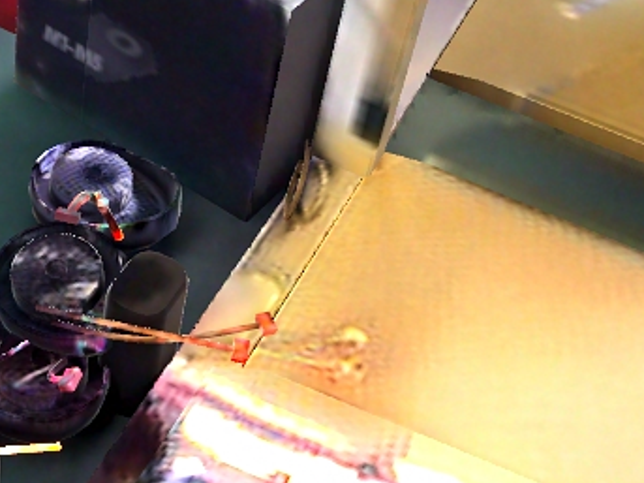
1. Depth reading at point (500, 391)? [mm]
approx. 720 mm
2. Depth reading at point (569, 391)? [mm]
approx. 728 mm
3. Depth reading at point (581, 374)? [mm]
approx. 738 mm
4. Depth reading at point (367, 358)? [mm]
approx. 718 mm
